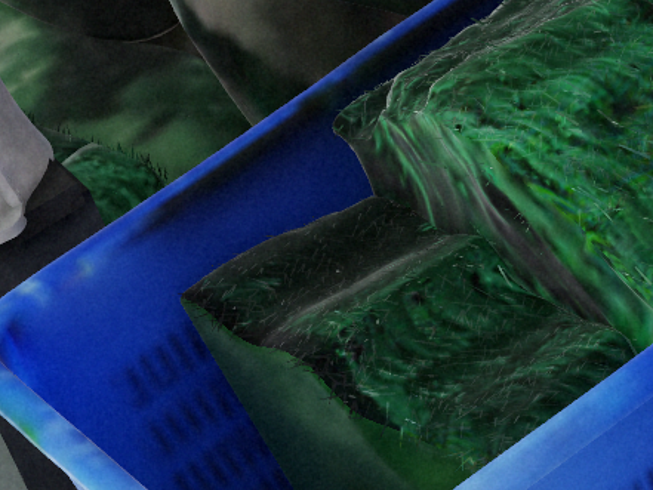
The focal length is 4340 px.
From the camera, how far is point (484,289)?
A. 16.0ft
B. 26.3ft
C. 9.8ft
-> C.
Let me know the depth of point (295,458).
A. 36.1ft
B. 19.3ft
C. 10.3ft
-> C.
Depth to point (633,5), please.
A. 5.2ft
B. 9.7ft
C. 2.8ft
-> B.
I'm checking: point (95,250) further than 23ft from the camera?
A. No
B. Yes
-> A.
